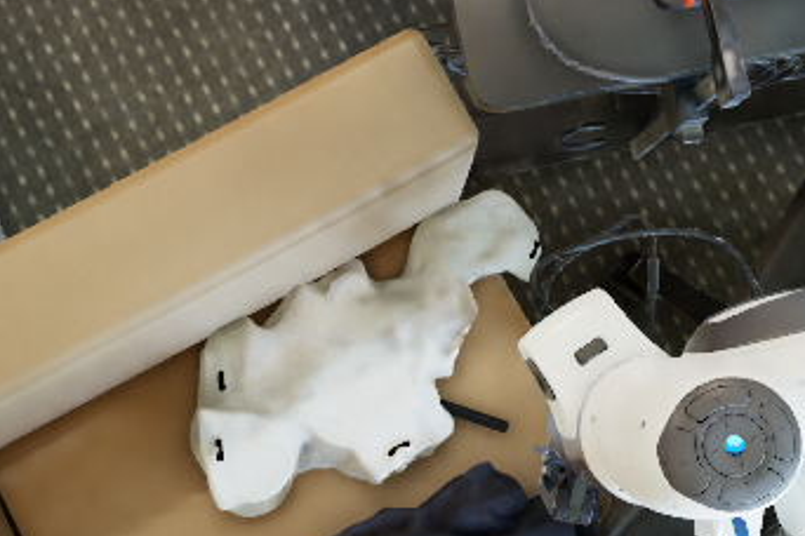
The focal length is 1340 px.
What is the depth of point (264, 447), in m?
1.13
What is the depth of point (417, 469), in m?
1.16
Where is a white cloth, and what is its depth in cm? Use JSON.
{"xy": [276, 389], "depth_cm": 114.0}
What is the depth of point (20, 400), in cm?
98.1
